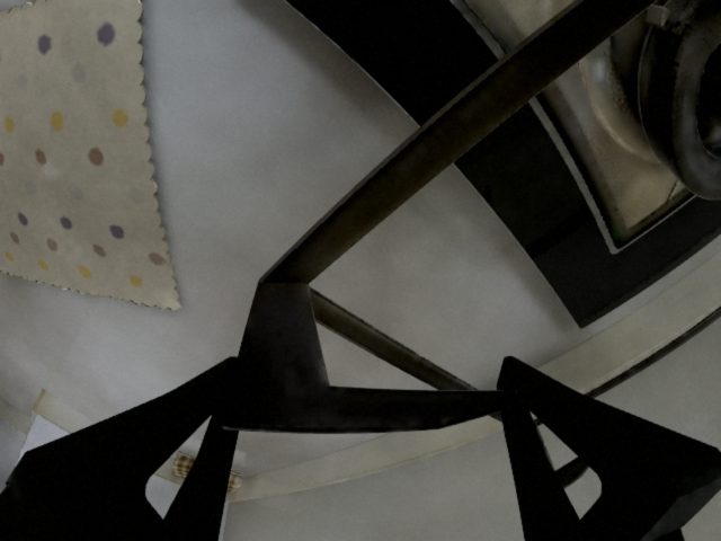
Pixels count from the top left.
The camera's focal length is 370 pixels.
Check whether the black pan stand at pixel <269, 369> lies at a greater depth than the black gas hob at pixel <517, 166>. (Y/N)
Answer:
N
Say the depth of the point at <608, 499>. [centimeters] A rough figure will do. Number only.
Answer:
5
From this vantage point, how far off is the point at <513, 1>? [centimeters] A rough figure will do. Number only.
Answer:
13
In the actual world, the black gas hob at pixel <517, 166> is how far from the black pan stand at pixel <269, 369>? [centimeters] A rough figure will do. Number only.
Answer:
17
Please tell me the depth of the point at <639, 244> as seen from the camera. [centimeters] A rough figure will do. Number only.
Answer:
22
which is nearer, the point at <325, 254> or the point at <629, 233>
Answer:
point at <325, 254>
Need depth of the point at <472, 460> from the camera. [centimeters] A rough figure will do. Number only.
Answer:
34
